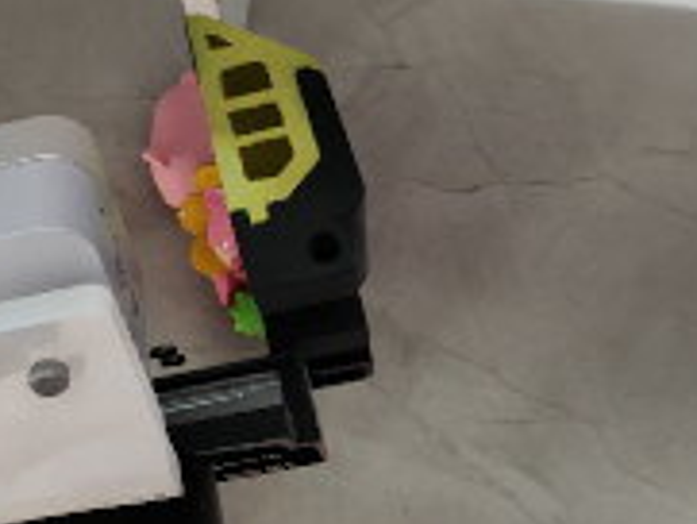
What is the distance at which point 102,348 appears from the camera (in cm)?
13.9

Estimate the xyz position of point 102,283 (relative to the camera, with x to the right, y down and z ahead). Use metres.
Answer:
(-0.032, 0.003, 0.139)

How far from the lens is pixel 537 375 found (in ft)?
1.301

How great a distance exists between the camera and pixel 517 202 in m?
0.407

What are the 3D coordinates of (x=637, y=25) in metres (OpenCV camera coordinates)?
(0.104, -0.089, 0.420)

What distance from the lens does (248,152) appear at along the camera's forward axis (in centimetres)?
21.6

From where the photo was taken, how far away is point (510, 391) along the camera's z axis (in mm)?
395

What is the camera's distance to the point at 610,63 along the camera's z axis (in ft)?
1.367

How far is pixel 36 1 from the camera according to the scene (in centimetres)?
41.9

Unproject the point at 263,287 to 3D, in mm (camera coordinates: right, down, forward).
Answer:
(-16, 4, 198)

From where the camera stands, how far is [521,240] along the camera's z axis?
40.5cm

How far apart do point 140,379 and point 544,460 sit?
26.5cm

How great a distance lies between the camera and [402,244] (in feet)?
1.325

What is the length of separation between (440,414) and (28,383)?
267 mm
